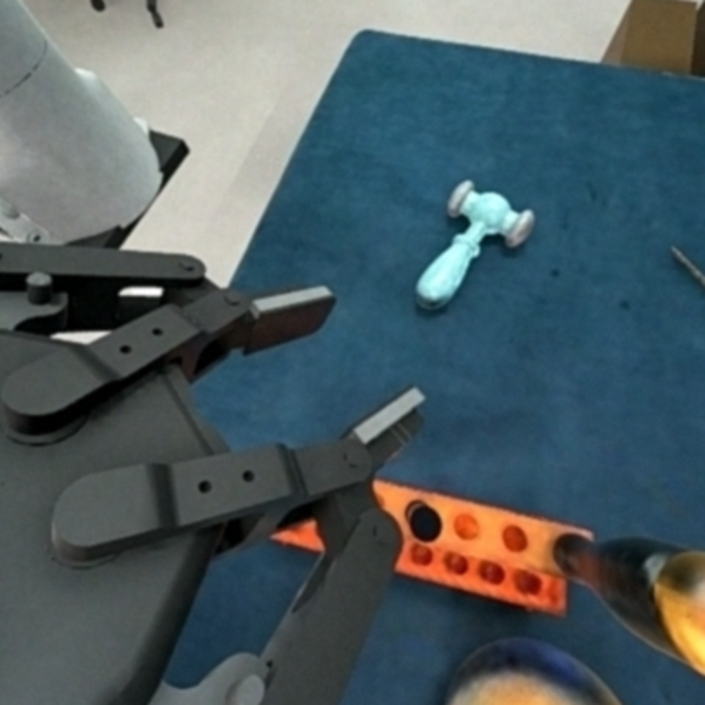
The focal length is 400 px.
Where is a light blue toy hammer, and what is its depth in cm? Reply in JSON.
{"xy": [436, 289], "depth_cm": 33.0}
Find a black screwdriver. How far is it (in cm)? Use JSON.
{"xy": [702, 615], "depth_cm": 9.9}
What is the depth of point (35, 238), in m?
0.401
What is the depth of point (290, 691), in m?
0.067
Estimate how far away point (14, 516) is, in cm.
6.8
